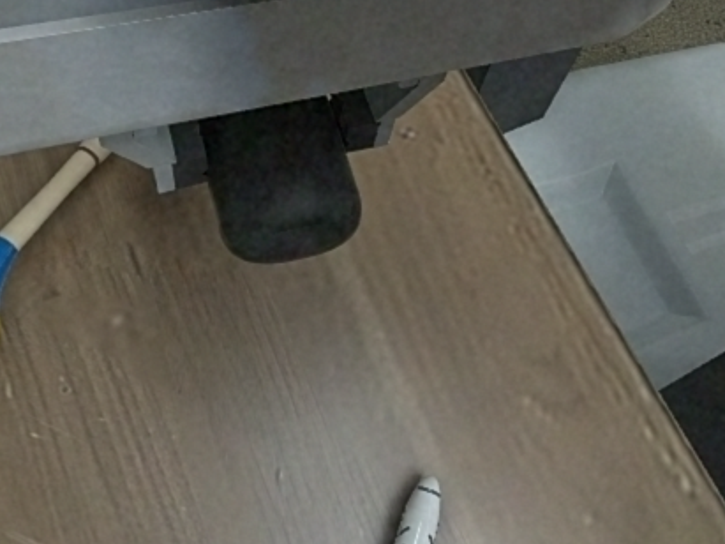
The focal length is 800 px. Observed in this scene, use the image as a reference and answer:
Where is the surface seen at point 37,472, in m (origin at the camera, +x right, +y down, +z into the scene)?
(-0.142, 0.084, 0.367)

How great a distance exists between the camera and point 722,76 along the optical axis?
109.4 centimetres

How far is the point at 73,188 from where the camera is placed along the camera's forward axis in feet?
1.323

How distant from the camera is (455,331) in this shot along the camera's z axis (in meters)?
0.412

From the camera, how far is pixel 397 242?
427 mm

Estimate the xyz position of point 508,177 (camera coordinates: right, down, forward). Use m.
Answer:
(0.083, -0.056, 0.450)

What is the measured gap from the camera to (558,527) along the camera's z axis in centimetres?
38.3

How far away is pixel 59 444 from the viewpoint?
1.220 feet

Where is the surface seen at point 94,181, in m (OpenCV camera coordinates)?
(-0.142, -0.051, 0.421)

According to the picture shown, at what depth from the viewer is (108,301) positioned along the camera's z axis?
0.398 metres

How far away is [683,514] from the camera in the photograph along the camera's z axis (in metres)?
0.392

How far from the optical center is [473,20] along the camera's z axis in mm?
177

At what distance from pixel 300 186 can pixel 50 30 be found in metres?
0.083
